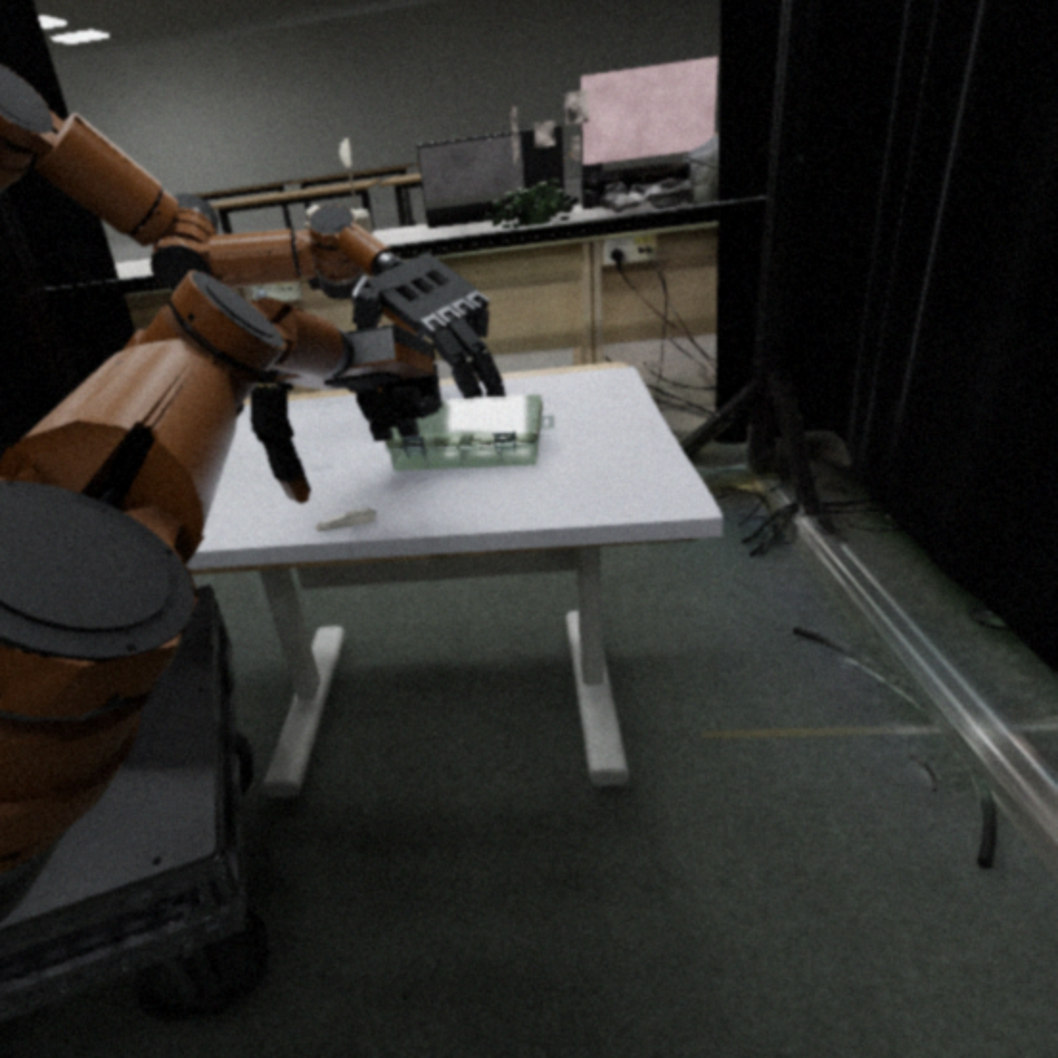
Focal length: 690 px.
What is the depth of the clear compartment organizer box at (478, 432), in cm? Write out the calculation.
Actual size ~ 20.4 cm
Edges: (393, 437), (551, 428)
Size in the image = sqrt((551 - 393)**2 + (437 - 428)**2) = 158 px
Distance from the camera = focal length * actual size / size in the image = 690 * 20.4 / 158 = 89.1 cm
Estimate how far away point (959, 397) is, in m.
1.338
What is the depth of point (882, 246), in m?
1.602
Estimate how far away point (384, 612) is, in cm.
171.7
